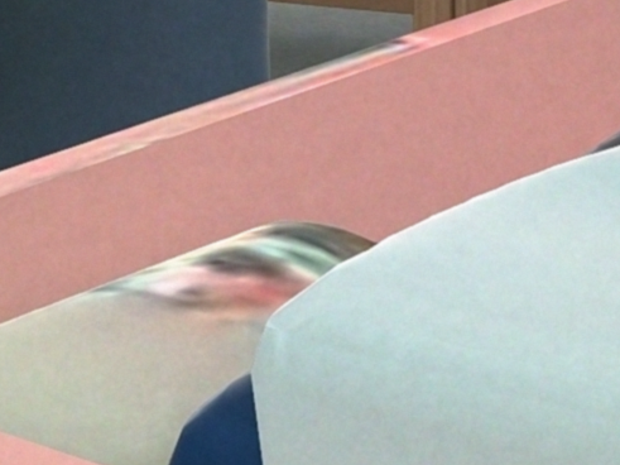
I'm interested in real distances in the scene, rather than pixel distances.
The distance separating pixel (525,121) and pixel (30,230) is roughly 16.2 cm.
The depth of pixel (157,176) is 40.7 cm.
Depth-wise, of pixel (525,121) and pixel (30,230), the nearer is pixel (30,230).
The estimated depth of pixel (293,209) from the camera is 44.1 cm.
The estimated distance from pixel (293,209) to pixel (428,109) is 5.0 cm.
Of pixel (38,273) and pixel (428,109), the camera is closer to pixel (38,273).
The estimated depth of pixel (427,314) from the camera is 24.8 cm.
